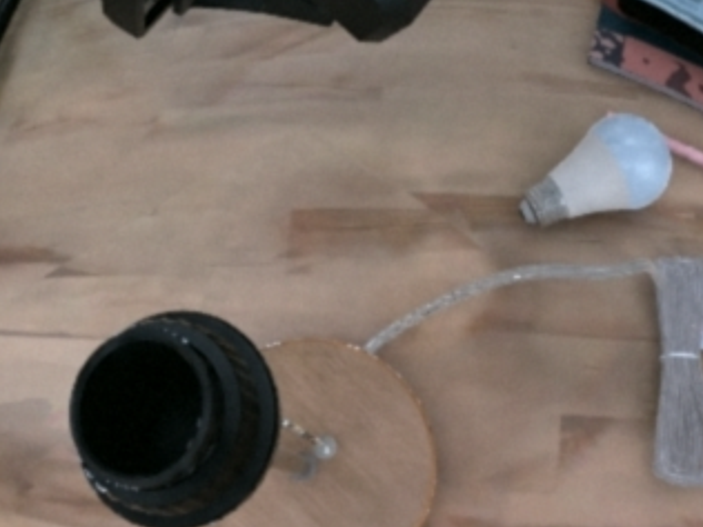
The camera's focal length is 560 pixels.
A string stretched from the white lightbulb located at (579,185) to the bundled clear lamp cord located at (688,394) would measure 5.3 inches.
Relative to the camera, the bundled clear lamp cord located at (688,394) sits at a depth of 10.9 inches.
From where the picture was taken, the lamp stand located at (348,490) is about 10.6 inches away.
Of point (459,74) and the white lightbulb located at (579,185), the lower depth value goes to the white lightbulb located at (579,185).
Of point (16,452) and point (479,85), the one with the larger depth is point (479,85).
Between point (239,439) and point (294,170), the lens is nearest to point (239,439).
The straight-line distance between the lamp stand located at (348,490) and point (459,74) is 11.9 inches.
